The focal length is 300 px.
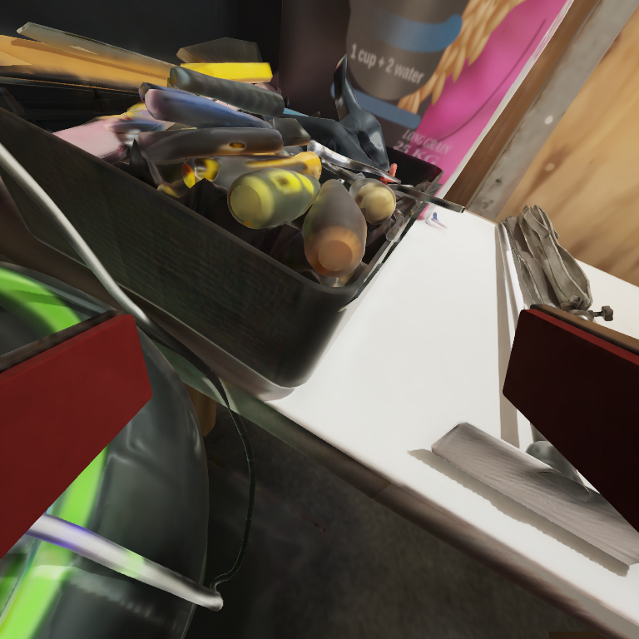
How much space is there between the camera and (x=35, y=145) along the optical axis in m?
0.158

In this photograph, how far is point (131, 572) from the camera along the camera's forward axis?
0.310 ft

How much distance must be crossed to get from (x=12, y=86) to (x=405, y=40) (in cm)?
35.7

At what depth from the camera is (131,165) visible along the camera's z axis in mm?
174

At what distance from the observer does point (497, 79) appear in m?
0.350

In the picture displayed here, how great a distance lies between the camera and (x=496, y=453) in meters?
0.174

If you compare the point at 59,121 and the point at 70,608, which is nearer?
the point at 70,608

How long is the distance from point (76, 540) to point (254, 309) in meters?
0.102

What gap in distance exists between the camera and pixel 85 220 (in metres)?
0.178

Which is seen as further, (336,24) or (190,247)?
(336,24)

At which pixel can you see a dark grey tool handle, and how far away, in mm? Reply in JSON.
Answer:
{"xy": [233, 91], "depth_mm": 252}

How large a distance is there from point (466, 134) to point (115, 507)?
0.500 meters

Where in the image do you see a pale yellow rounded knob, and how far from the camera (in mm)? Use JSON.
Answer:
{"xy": [376, 192], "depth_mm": 202}

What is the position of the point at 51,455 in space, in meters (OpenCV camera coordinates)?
(-0.045, 0.023, 0.050)

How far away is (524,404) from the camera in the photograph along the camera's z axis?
68mm

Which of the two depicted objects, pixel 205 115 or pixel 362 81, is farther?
pixel 362 81

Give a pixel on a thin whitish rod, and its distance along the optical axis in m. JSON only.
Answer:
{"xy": [83, 541], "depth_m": 0.086}

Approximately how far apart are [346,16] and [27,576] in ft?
1.633

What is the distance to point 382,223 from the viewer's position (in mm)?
227

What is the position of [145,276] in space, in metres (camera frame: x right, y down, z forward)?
(-0.109, -0.027, 0.185)
